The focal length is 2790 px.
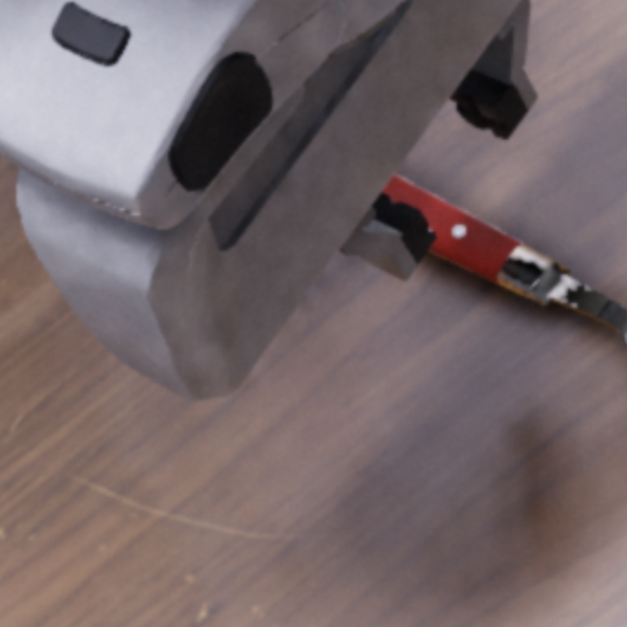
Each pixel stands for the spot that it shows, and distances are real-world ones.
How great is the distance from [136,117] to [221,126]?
0.066ft

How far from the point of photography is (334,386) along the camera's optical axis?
31.36 inches

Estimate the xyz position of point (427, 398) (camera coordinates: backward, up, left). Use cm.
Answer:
(-78.3, -2.4, -3.2)

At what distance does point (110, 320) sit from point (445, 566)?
0.135 m

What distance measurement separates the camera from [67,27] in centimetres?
63.0

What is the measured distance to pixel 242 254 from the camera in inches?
26.48

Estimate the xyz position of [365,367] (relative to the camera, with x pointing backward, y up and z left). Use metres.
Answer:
(-0.796, -0.016, -0.015)

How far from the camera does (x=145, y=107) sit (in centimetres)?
61.6

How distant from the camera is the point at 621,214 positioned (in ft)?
2.591

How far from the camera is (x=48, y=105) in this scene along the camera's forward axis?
0.630 metres

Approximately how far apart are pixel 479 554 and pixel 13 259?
19.5 cm

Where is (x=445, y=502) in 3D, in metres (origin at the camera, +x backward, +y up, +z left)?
(-0.764, -0.052, -0.036)

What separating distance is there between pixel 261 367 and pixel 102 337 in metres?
0.124

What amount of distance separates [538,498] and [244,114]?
176mm

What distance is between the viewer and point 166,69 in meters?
0.615

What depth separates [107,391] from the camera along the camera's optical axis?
2.708ft

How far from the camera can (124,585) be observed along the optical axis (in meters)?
0.790
